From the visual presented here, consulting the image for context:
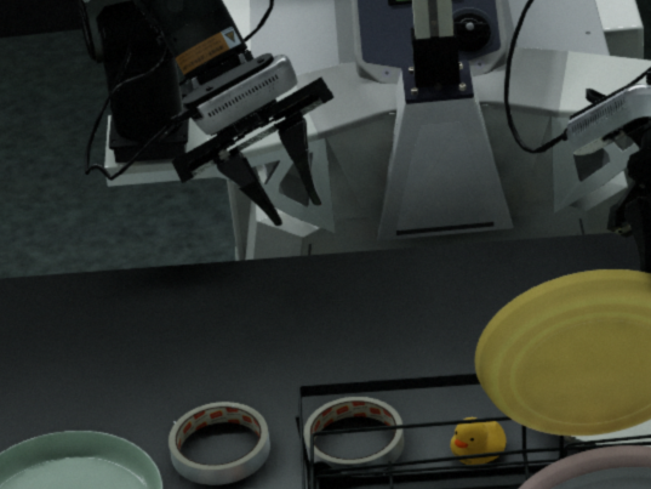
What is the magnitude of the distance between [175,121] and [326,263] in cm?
51.4

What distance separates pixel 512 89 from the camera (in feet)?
7.54

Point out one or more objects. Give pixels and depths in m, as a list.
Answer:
- yellow plate [550,357]: 1.618 m
- white tape roll [215,478]: 1.924 m
- black dish rack [412,385]: 1.830 m

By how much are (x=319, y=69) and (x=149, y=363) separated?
466 millimetres

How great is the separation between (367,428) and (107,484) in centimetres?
25.5

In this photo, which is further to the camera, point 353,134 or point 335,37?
point 335,37

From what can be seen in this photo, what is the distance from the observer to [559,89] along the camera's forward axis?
92.01 inches

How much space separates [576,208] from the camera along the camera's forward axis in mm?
2397

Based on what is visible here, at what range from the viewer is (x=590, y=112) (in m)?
1.60

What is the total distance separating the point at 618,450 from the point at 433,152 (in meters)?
0.69

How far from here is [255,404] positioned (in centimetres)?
201.2

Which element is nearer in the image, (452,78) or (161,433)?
(161,433)

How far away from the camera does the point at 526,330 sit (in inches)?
62.74

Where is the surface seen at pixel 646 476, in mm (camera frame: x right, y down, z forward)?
(244, 176, 1619)

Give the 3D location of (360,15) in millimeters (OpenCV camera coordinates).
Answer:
(38, -250, 2330)

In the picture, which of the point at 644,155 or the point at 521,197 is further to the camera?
the point at 521,197

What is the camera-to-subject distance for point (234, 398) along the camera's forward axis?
202.1cm

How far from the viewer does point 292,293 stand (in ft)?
7.02
